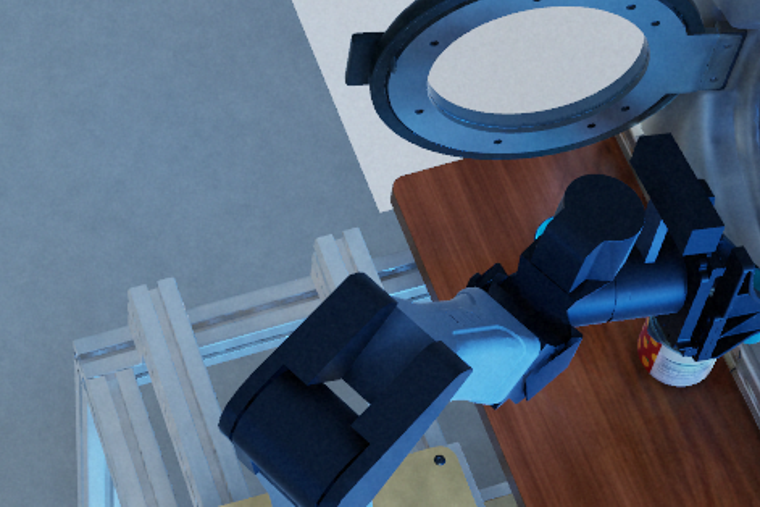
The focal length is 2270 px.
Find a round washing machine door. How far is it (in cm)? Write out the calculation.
Position in the image: (528, 67)
Edges: (371, 96), (700, 14)
Size in the image = √((700 - 371)² + (96 - 14)²) = 339 px
Physical size ≈ 25.1 cm
Depth = focal length × physical size / size in the image = 2270 × 25.1 / 339 = 168.1 cm
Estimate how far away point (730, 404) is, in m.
1.802
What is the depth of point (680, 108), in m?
1.803
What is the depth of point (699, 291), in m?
1.582
